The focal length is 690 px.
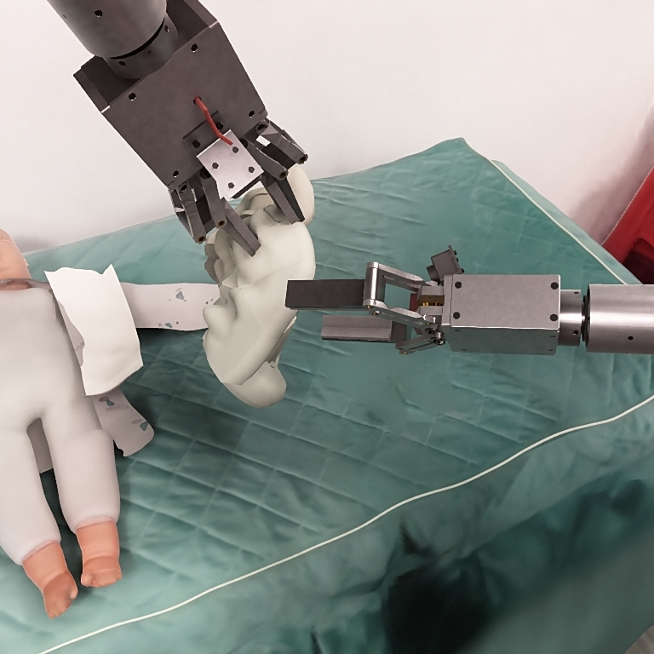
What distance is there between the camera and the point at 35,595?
2.134ft

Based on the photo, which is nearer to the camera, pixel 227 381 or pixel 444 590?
pixel 227 381

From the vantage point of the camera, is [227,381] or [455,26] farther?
[455,26]

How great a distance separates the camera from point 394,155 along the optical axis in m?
1.199

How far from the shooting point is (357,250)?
992 mm

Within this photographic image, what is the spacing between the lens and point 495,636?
0.859 metres

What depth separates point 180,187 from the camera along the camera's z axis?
454 mm

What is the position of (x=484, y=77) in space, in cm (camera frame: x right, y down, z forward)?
(26.7, -42.2, 116.9)

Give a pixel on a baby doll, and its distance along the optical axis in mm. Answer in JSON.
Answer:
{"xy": [75, 410], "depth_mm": 718}

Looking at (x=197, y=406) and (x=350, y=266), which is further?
(x=350, y=266)

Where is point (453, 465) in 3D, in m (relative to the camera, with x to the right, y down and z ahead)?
(0.140, 0.153, 0.764)

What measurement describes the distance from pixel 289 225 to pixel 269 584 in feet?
1.185

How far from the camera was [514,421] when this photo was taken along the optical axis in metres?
0.804

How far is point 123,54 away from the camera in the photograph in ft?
1.190

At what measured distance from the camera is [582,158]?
143.9 centimetres

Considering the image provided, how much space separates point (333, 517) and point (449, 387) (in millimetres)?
214

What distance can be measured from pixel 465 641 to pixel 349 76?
800 mm

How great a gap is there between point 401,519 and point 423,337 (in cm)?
26.3
